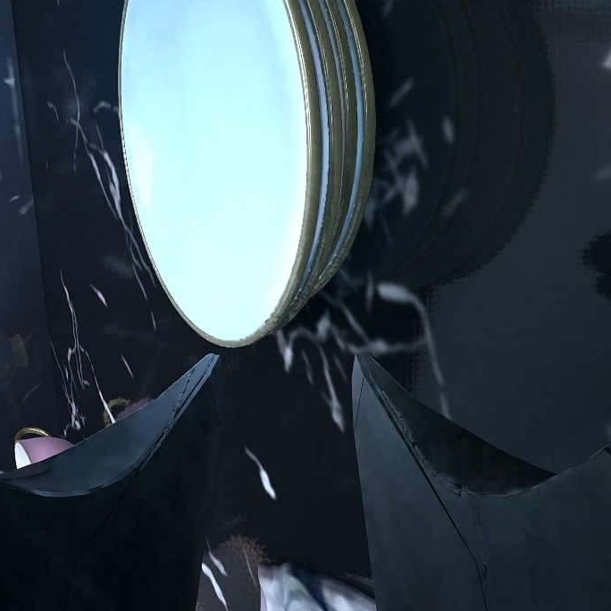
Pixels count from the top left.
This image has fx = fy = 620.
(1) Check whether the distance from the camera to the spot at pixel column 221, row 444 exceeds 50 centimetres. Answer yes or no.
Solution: no
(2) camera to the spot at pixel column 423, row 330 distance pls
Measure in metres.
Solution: 0.213 metres
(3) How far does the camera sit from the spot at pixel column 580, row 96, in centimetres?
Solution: 15.3 centimetres
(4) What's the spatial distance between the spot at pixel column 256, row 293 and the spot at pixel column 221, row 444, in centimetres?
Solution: 17.8 centimetres
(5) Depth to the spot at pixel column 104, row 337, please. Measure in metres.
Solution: 0.489 metres
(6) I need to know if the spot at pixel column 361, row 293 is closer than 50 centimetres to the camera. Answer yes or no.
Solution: yes
